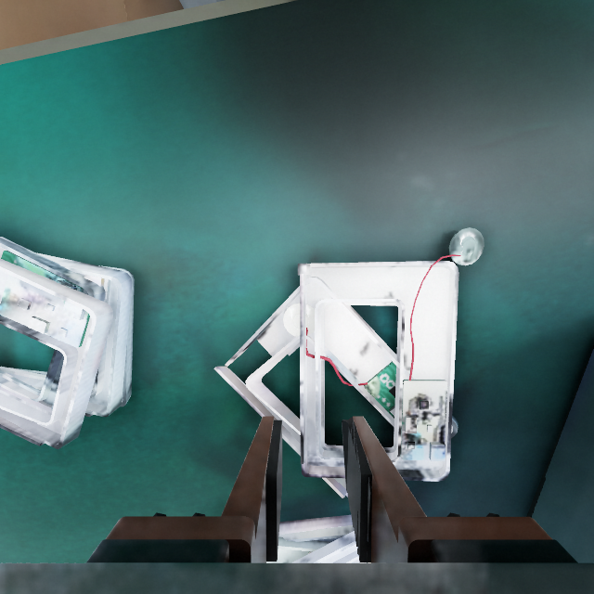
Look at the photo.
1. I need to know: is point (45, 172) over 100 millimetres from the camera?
Yes.
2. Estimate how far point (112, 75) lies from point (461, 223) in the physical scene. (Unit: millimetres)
158 millimetres.
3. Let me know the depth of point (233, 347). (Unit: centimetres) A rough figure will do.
16 centimetres.
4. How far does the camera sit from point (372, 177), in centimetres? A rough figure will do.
15 centimetres.
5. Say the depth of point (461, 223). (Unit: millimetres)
151 millimetres.
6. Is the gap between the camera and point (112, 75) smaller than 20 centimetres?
Yes.
